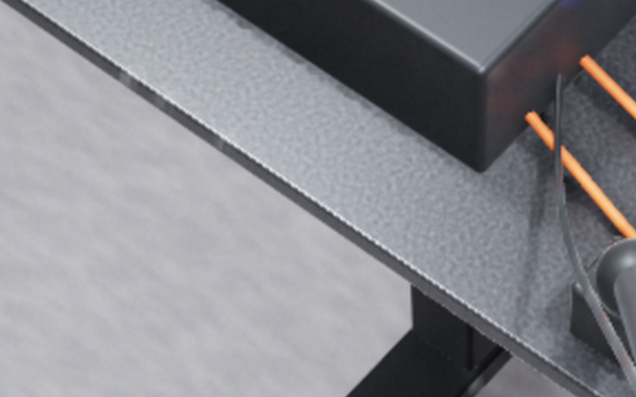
**Question:** As seen in the photo, which lies farther from the camera: the surface at (352, 95) or the surface at (36, 338)?
A: the surface at (352, 95)
B: the surface at (36, 338)
**Answer:** B

**Question:** What margin of depth does the surface at (394, 327) have over the surface at (341, 124)?
A: 0.8 m
B: 0.4 m
C: 1.7 m
**Answer:** A

**Question:** What's the distance from my viewpoint to the surface at (433, 338)?
A: 1.1 m
B: 2.1 m
**Answer:** B

**Question:** What's the camera's distance to the surface at (350, 84)?
A: 1.4 m
B: 3.4 m
C: 2.2 m
D: 0.9 m
**Answer:** A

**Question:** What's the depth to the surface at (537, 60)?
A: 1.4 m
B: 0.6 m
C: 2.0 m
D: 0.9 m
**Answer:** A

**Question:** If I drew a straight line from the surface at (341, 124) to the surface at (433, 338), how long would it be?
A: 0.7 m
B: 1.0 m
**Answer:** A

